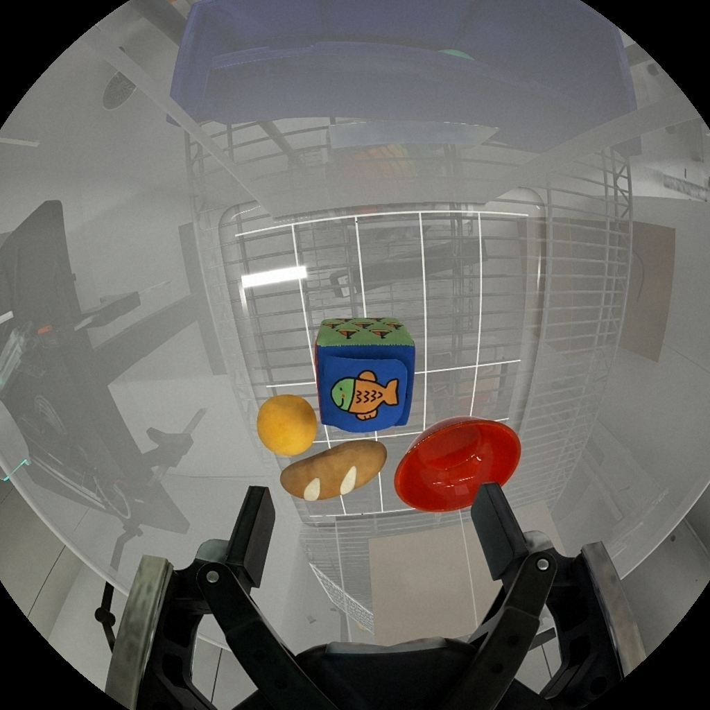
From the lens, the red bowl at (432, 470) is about 15 inches away.
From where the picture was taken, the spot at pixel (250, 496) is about 4 inches away.
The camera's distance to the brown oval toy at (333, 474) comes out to 12 inches.
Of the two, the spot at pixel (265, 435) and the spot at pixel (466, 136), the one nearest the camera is the spot at pixel (466, 136).
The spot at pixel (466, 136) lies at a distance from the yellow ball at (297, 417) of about 10 inches.
